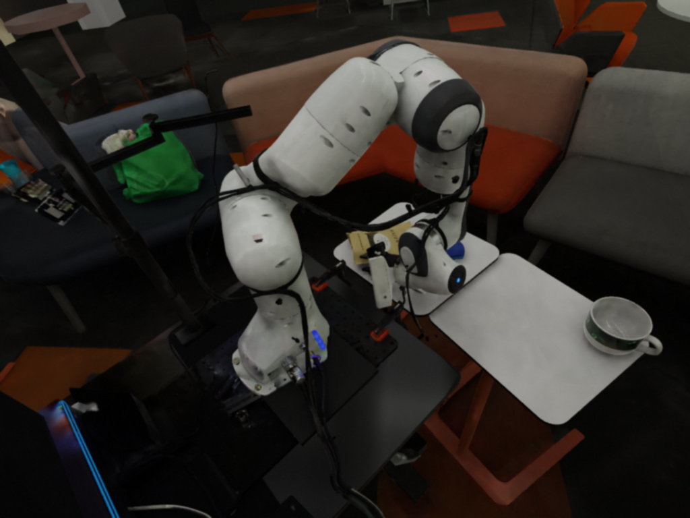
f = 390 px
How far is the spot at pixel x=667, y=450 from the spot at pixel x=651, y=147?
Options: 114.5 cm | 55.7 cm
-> 114.5 cm
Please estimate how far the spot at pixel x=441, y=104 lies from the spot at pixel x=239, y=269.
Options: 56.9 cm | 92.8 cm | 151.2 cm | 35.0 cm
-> 35.0 cm
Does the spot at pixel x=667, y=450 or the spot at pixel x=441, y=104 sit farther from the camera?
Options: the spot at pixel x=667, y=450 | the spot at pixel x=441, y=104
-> the spot at pixel x=667, y=450
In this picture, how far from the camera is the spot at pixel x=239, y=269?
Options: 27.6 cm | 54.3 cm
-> 54.3 cm
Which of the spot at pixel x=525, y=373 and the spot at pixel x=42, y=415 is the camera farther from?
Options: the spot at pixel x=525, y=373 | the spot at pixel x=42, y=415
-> the spot at pixel x=525, y=373
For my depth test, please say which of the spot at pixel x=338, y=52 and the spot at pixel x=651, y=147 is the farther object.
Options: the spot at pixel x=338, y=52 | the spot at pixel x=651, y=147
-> the spot at pixel x=338, y=52
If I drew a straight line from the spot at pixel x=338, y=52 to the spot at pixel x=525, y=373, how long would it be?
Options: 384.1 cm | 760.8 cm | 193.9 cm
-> 193.9 cm
